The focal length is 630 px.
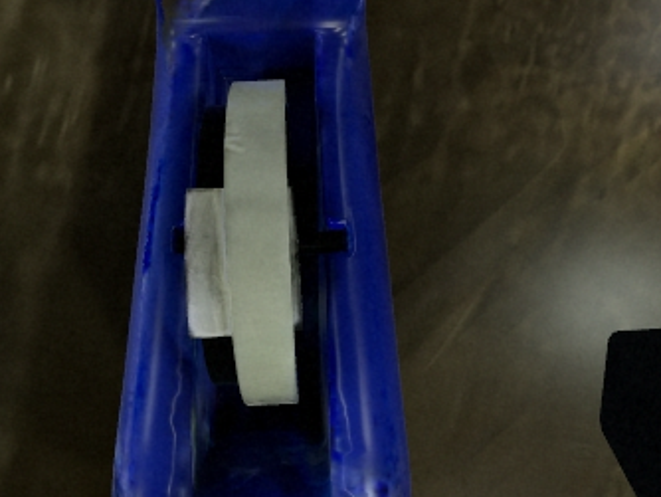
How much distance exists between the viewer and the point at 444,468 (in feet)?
0.809

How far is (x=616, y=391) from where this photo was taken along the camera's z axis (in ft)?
0.282

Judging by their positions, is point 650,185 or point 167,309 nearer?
point 167,309

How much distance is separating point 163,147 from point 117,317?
0.321ft

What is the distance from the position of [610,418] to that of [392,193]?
0.543 ft

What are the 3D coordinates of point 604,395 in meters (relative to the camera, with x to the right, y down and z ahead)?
(0.037, 0.020, 0.089)

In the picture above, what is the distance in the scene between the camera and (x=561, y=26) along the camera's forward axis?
9.92 inches

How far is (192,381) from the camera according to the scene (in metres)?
0.147

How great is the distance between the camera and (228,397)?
212 mm

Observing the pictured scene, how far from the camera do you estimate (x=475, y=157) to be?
249 millimetres

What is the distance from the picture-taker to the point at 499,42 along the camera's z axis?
0.821 feet

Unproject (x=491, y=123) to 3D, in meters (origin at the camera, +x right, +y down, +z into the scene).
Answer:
(0.062, -0.049, 0.250)

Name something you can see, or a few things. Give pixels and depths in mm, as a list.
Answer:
- tape roll [246, 224]: 122 mm

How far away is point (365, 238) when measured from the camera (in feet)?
0.526

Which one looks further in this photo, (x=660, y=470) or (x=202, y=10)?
(x=202, y=10)

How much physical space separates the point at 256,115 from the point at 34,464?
181 mm
